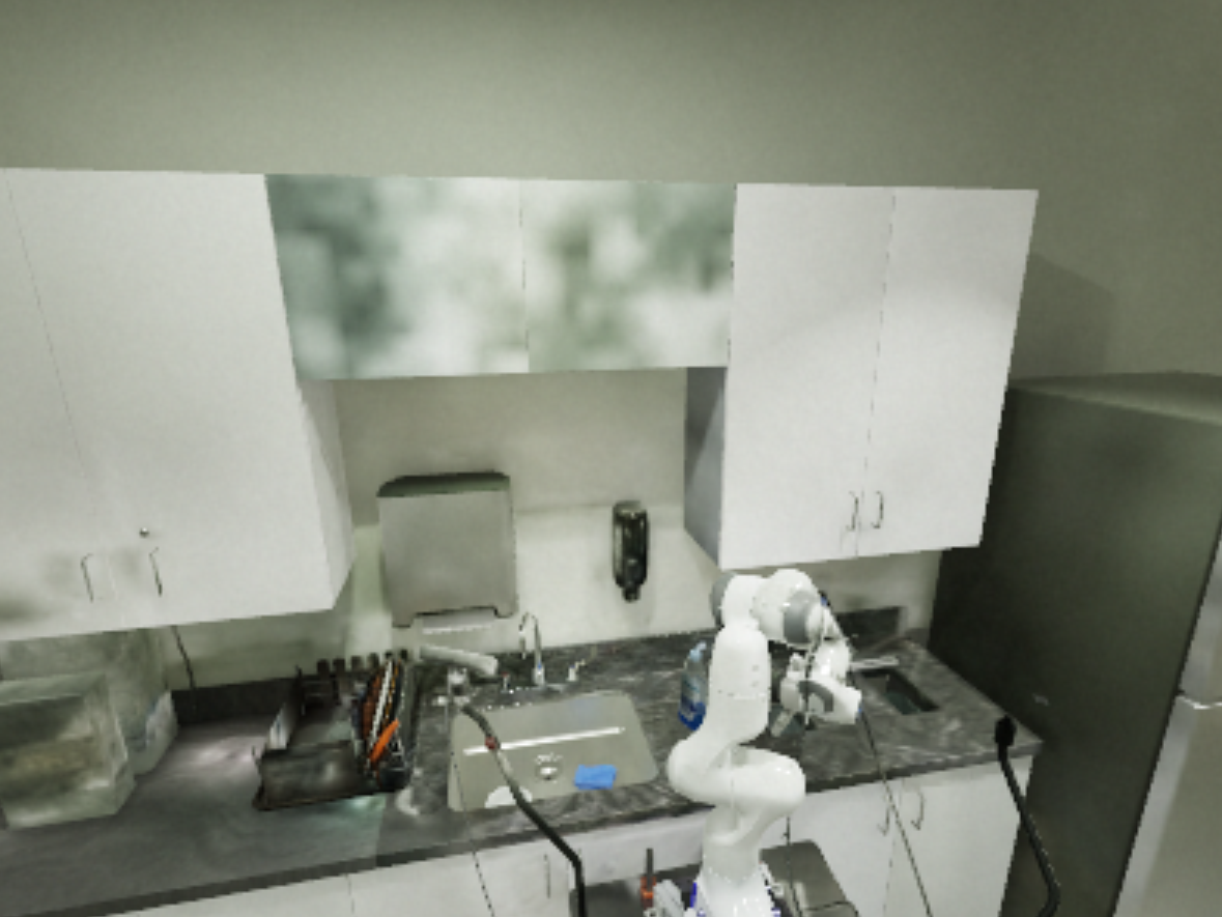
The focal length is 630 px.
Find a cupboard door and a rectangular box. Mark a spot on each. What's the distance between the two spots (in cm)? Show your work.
Cupboard door: pixel (782, 346), depth: about 154.5 cm
Rectangular box: pixel (88, 744), depth: about 144.6 cm
Difference in the image plane: about 185.5 cm
Depth difference = 154.5 - 144.6 = 9.9 cm
Distance = sqrt(difference in the image plane^2 + depth difference^2) = sqrt(185.5^2 + 9.9^2) = 185.8 cm
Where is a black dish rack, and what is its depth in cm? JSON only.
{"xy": [290, 750], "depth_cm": 152.2}
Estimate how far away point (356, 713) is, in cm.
186.1
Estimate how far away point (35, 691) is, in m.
1.420
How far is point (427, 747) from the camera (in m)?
1.722
